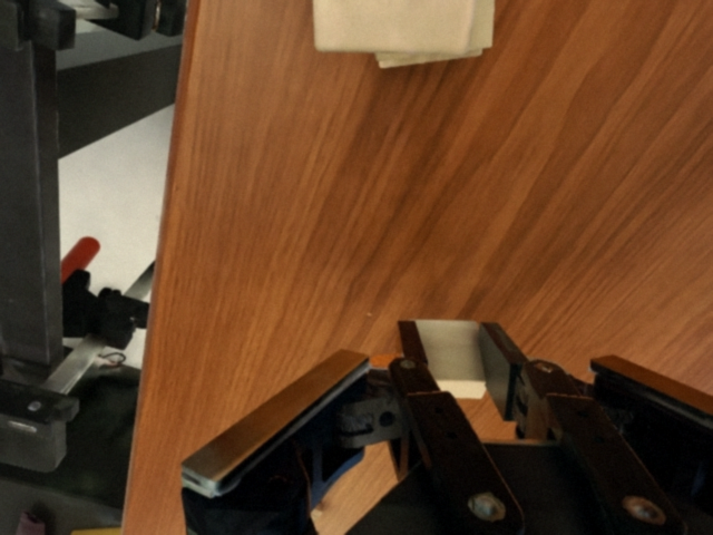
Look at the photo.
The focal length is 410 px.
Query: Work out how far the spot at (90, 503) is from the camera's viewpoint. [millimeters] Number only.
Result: 1026
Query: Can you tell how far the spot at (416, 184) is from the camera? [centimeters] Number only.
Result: 16.7
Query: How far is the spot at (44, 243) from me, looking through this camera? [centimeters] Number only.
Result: 25.1
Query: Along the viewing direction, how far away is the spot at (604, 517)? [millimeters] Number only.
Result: 67
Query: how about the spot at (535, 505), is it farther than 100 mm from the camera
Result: nope
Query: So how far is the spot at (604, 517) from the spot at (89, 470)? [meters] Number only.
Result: 1.334
